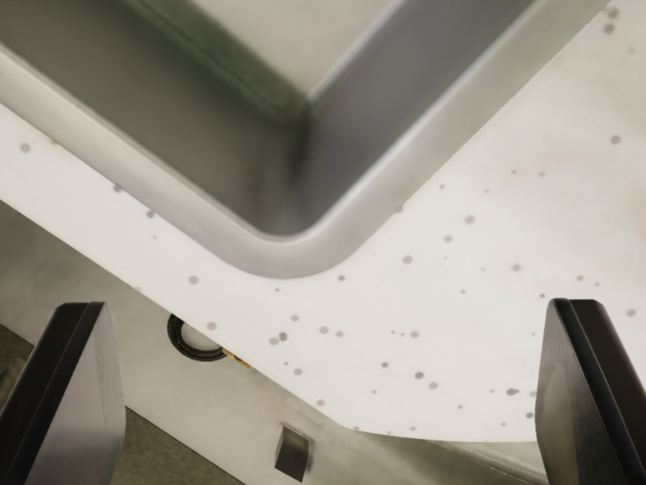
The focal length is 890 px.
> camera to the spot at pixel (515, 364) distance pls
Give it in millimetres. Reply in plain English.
290 millimetres.
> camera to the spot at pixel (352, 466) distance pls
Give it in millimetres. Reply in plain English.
1075 millimetres.
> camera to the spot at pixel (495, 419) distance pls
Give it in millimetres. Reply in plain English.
302 millimetres.
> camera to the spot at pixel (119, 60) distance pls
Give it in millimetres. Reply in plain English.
273 millimetres.
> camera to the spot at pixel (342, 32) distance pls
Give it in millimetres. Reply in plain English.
308 millimetres.
